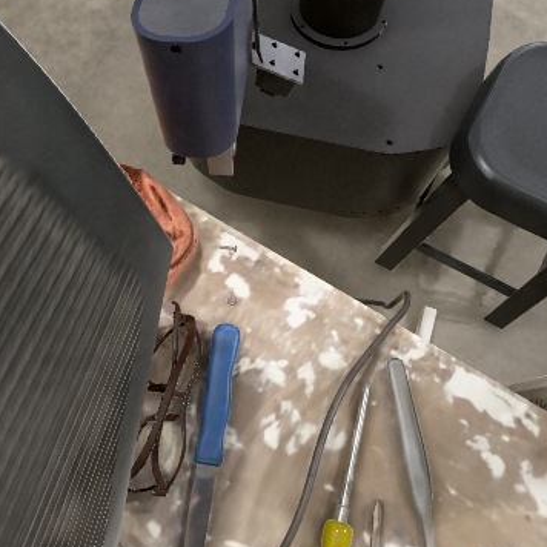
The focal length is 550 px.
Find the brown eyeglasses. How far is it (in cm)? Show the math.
Pixel: (166, 435)
Edge pixels: (152, 492), (186, 315)
Apparent size = sqrt((186 - 152)^2 + (492 - 315)^2) = 180 px
Actual size: about 13.7 cm
Distance from the camera = focal length * actual size / apparent size = 550 * 13.7 / 180 = 41.9 cm
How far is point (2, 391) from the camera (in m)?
0.19
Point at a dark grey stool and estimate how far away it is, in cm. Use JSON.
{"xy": [533, 120], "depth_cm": 90.1}
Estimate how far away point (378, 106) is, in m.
1.00
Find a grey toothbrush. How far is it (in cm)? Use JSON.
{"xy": [401, 394], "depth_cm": 43.2}
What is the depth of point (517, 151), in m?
0.88
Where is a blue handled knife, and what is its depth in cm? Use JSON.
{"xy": [209, 427], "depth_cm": 42.4}
